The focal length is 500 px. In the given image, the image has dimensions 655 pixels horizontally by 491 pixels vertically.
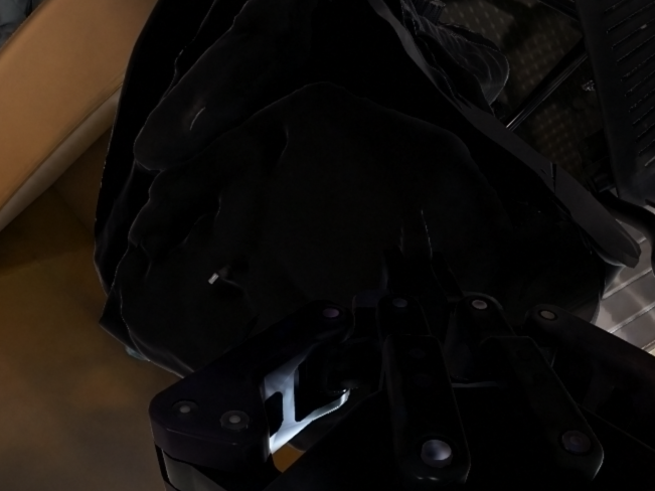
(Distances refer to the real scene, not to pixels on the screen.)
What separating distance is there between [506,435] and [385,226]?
9.9 centimetres

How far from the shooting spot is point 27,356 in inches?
21.39

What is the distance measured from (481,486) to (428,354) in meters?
0.031

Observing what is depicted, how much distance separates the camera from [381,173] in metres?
0.174

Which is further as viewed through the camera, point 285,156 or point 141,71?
point 141,71

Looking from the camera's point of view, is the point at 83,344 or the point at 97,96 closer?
the point at 97,96

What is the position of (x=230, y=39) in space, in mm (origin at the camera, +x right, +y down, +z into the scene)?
(-39, -85, 190)

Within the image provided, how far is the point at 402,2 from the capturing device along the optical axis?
0.887ft

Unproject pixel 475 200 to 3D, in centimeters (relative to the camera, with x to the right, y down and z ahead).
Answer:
(6.0, -1.8, 19.5)

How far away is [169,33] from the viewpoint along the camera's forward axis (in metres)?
0.226

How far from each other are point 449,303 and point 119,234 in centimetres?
21.8

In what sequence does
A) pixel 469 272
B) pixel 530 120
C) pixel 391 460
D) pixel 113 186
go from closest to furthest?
pixel 391 460 → pixel 469 272 → pixel 113 186 → pixel 530 120

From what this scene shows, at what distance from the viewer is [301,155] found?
0.194 m

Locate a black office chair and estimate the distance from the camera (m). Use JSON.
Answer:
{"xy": [620, 37], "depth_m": 0.551}

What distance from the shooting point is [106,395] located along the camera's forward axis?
607 millimetres

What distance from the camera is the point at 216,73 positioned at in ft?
0.619

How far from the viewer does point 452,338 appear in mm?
133

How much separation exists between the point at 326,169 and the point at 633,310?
0.763 m
